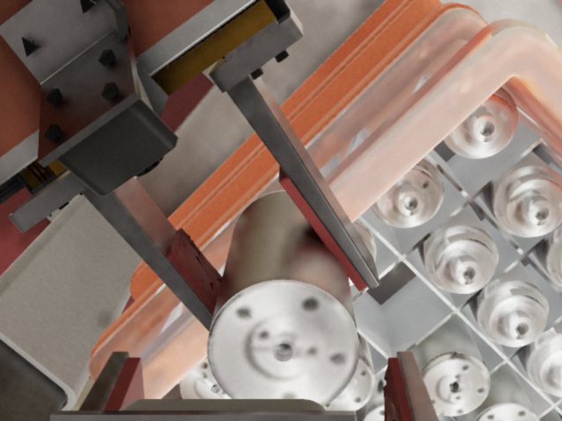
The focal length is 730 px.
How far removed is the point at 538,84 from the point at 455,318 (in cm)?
16.9

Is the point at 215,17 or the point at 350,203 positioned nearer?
the point at 215,17

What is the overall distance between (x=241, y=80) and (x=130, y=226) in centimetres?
5.3

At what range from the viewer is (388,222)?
37.7cm

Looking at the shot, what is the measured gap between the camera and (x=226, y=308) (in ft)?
0.60

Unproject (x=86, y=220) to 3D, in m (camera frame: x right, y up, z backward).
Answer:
(-0.272, -0.014, -1.033)

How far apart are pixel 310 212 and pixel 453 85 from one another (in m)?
0.12

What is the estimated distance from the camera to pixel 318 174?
0.725 ft

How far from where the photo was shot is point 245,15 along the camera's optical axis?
0.19m

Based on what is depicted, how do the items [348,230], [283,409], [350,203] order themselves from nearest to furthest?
[283,409] → [348,230] → [350,203]

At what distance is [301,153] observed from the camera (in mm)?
211

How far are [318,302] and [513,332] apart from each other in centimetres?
22.9

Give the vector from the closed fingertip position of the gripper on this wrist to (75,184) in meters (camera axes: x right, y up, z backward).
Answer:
(-0.052, 0.049, -0.036)

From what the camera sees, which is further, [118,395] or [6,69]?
[6,69]

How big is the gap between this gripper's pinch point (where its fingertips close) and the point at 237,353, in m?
0.02

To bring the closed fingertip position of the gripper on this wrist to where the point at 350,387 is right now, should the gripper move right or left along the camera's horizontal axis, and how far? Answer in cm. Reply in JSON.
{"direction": "right", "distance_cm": 4.1}

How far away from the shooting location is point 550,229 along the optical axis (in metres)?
0.37

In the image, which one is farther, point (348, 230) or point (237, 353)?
point (348, 230)

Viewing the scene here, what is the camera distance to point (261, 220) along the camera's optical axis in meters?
0.23

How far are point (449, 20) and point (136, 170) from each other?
280 mm

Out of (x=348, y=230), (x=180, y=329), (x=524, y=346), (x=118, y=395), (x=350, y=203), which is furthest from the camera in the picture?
(x=524, y=346)

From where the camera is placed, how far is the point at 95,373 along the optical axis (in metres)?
0.48

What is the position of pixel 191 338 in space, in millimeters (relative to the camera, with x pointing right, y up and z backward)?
(-41, -59, -342)

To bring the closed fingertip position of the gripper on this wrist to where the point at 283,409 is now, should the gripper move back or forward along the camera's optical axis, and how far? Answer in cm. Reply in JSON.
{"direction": "back", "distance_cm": 8.9}

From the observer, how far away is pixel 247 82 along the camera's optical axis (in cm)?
19.8

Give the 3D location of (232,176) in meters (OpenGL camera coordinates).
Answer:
(-0.038, 0.026, -0.572)

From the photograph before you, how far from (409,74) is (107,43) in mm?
260
